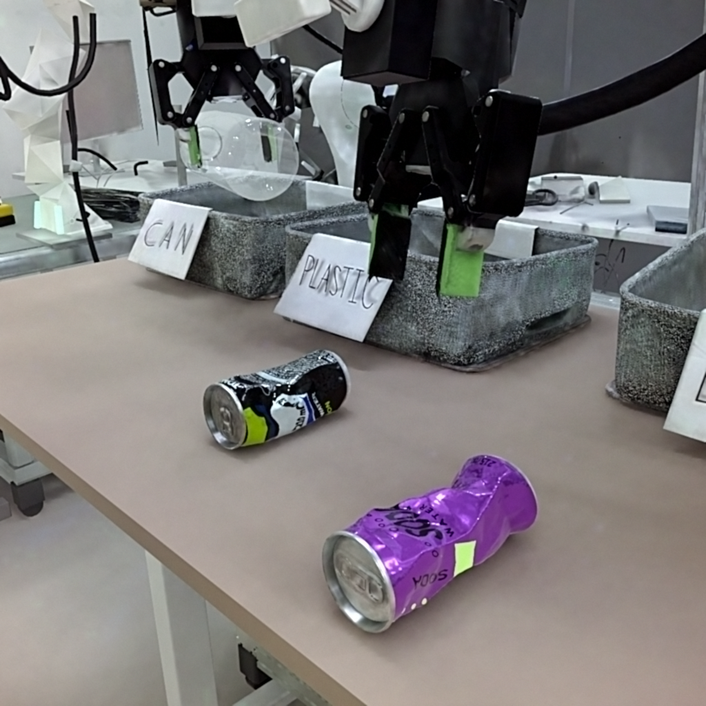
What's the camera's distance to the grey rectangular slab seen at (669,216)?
Close to 1476 mm.
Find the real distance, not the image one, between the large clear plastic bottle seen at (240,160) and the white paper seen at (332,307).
The distance is about 162 mm.
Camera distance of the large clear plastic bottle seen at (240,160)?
The camera is 722 mm from the large clear plastic bottle seen at (240,160).
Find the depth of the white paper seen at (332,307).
Approximately 765 mm.
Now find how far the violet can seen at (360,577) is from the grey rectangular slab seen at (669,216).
approx 1288 mm
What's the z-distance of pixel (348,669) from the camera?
Pixel (348,669) sits about 374 mm away.
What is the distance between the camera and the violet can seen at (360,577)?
Depth: 393 mm.
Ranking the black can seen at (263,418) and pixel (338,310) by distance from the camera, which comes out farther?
Farther: pixel (338,310)
